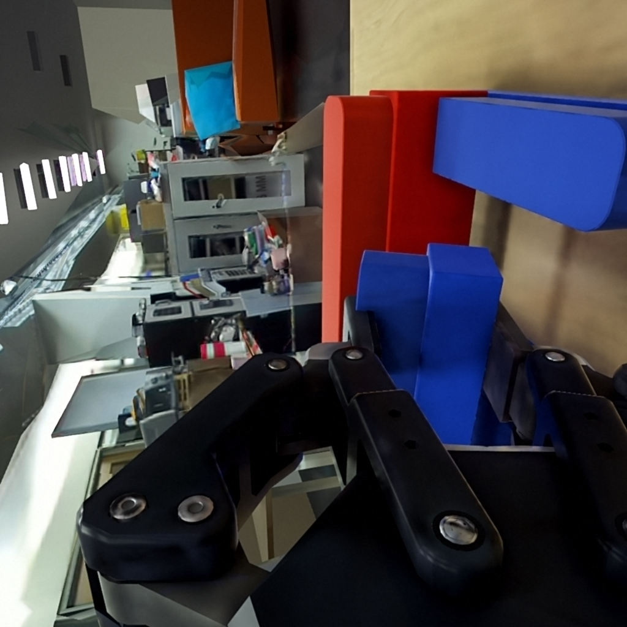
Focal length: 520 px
- the spot at column 247, row 442 distance to camera: 10.2 cm
- the long blue block seen at column 548, row 139 distance from lens: 14.2 cm
- depth at the spot at column 269, row 436: 11.9 cm
